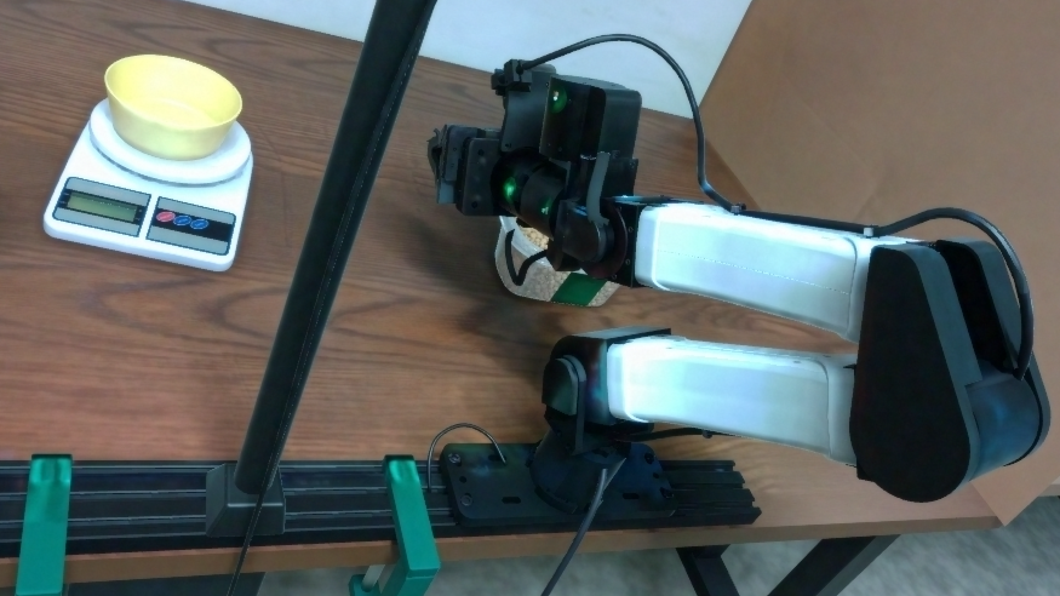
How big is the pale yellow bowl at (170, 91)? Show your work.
True span ≈ 11.4 cm
Edge pixels: (105, 86), (229, 128)
Apparent span = √((229 − 105)² + (128 − 86)²) = 131 px
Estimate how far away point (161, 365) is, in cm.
68.5
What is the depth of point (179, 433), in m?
0.645
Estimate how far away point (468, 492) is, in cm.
66.5
